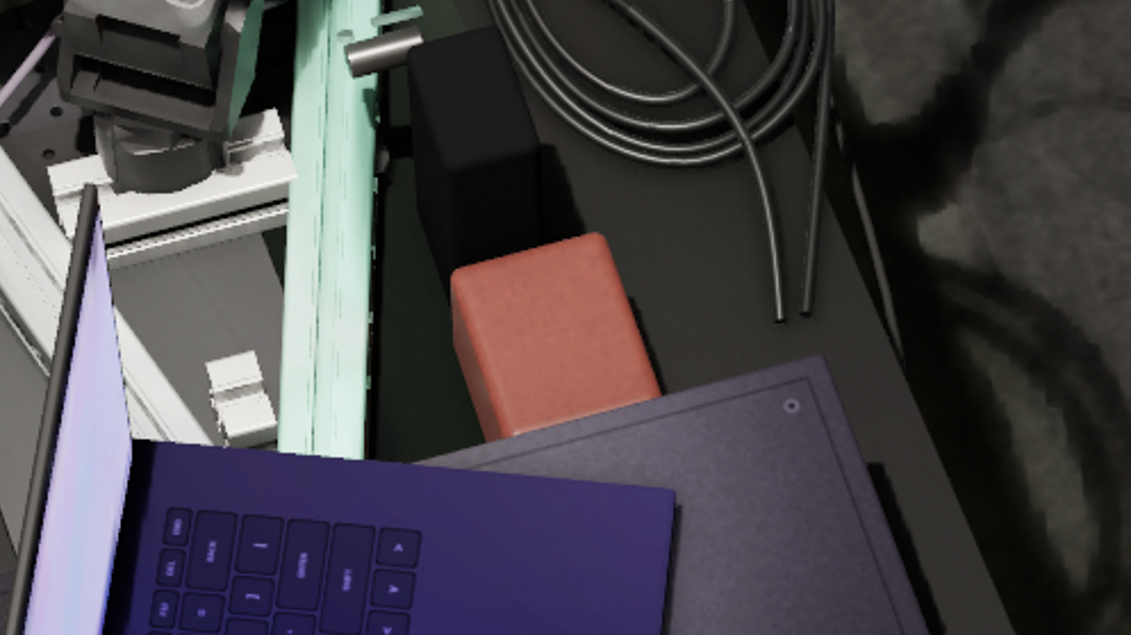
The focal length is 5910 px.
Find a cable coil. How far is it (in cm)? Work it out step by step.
Position in the image: (524, 58)
Endpoints: (531, 88), (834, 28)
Size in the image = √((834 − 531)² + (88 − 28)²) = 309 px
Physical size ≈ 14.5 cm
Depth = focal length × physical size / size in the image = 5910 × 14.5 / 309 = 277.3 cm
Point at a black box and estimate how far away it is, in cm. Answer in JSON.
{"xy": [465, 110], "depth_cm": 258.6}
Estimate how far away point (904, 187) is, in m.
3.853
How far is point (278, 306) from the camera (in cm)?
269.6
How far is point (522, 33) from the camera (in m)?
2.775
